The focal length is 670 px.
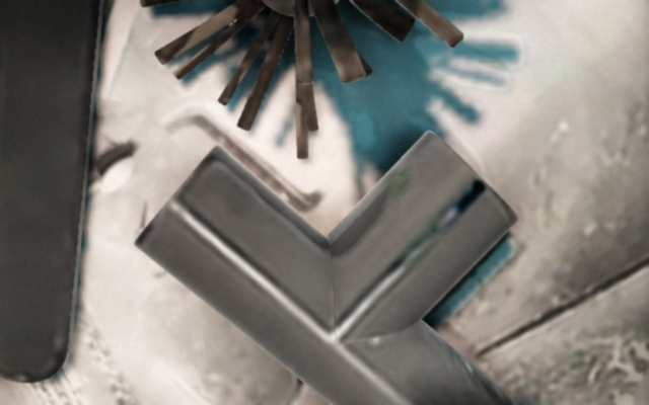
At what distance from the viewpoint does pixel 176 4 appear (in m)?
0.149

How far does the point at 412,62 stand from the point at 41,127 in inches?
3.33

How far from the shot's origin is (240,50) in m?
0.151

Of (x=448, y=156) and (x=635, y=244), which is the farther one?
(x=635, y=244)

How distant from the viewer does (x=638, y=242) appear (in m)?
0.166

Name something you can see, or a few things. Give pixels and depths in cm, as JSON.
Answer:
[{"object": "fringed grey pipe", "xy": [352, 65], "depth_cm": 10.5}, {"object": "grey tee fitting", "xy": [384, 277], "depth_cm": 13.4}]

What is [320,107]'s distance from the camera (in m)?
0.155

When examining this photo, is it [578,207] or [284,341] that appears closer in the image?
[284,341]

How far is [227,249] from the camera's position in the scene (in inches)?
5.12

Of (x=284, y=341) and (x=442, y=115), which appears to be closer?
(x=284, y=341)

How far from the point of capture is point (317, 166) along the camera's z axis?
0.515ft

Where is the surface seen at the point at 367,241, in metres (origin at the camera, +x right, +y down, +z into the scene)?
(0.009, 0.008, 0.136)

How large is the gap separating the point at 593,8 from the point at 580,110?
0.078ft

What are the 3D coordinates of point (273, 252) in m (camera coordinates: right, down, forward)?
(-0.010, 0.010, 0.132)

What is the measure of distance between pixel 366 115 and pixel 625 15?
6.5 centimetres

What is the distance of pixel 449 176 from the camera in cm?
13.3

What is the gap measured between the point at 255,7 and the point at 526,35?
0.064m

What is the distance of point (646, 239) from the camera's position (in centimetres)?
16.6
